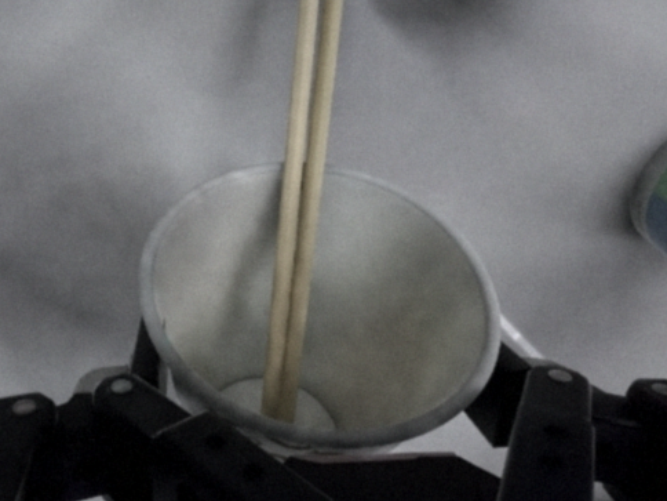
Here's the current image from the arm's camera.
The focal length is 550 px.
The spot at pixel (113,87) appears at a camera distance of 19 cm.
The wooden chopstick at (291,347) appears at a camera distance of 16 cm.
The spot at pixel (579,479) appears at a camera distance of 9 cm.
